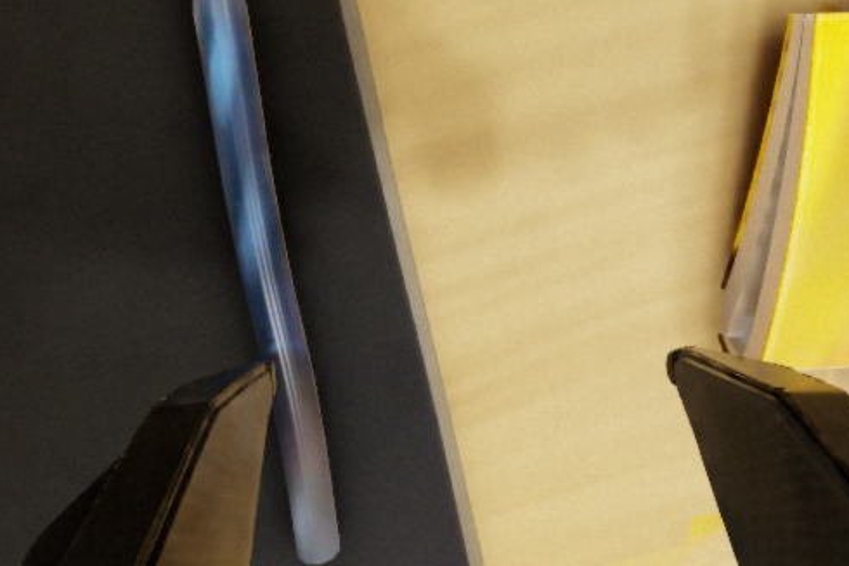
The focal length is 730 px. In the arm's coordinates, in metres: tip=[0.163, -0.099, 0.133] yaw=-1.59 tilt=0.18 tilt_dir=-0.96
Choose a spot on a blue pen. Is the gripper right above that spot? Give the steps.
Blue pen: pixel (253, 206)
Spot straight below the gripper: (413, 258)
Offset right in the image ≈ -0.032 m
Offset up in the image ≈ 0.016 m
Image right, in the arm's axes = (cos(yaw), sin(yaw)) = (cos(-1.59), sin(-1.59)) = (-0.019, -1.000)
Image up, in the arm's axes = (-sin(yaw), cos(yaw)) = (1.000, -0.019)
Move = offset right × image right + offset up × image up = -0.032 × (-0.019, -1.000) + 0.016 × (1.000, -0.019) = (0.017, 0.032) m
New position = tip + move = (0.163, -0.099) + (0.017, 0.032) = (0.180, -0.067) m
Length of the move = √(0.017² + 0.032²) = 0.036 m
Lined up (within 0.02 m)? 0.036 ≥ 0.02, so no
